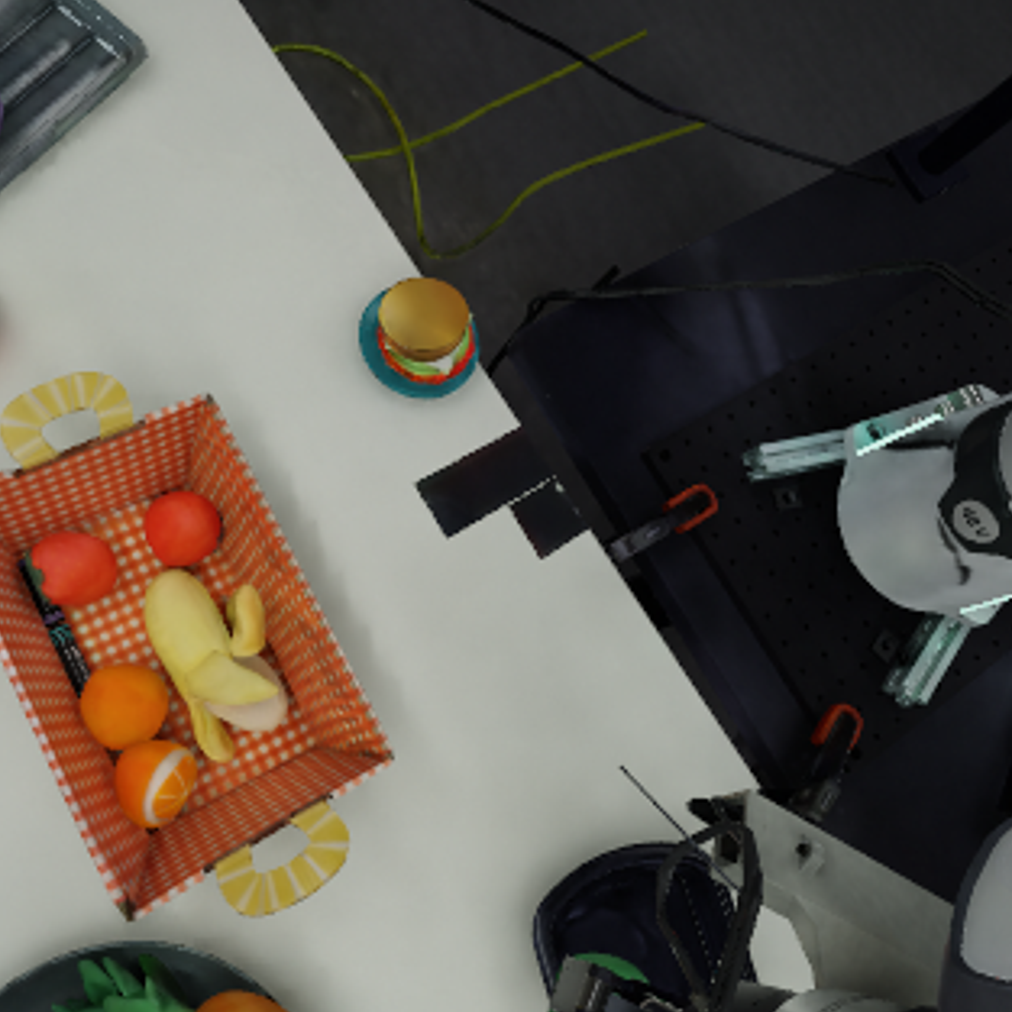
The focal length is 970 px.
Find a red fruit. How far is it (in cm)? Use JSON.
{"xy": [92, 567], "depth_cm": 61.9}
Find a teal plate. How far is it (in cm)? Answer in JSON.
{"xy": [376, 357], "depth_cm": 75.7}
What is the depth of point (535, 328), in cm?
80.9
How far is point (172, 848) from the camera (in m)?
0.598
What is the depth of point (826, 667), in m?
0.781
